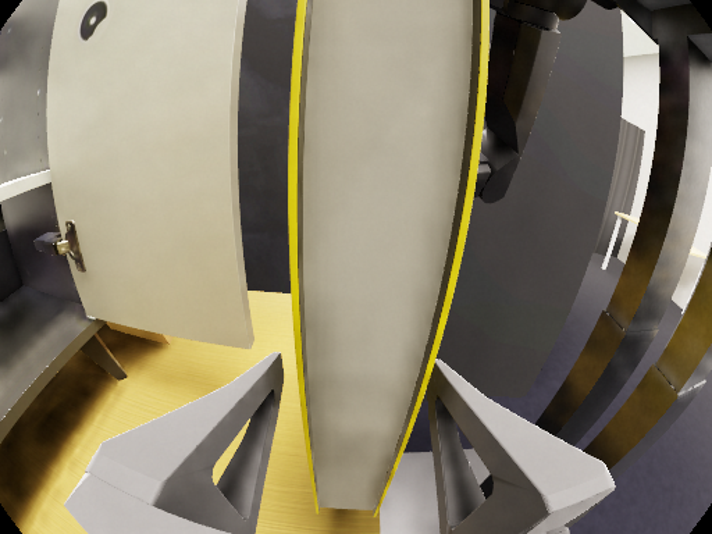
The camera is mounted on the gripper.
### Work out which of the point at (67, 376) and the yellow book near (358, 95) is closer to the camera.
The yellow book near (358, 95).

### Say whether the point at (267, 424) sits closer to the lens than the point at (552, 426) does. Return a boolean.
True

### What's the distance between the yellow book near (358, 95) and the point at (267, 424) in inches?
4.0 inches.

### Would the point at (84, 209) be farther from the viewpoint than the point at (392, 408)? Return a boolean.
True

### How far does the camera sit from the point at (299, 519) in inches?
8.6 inches.

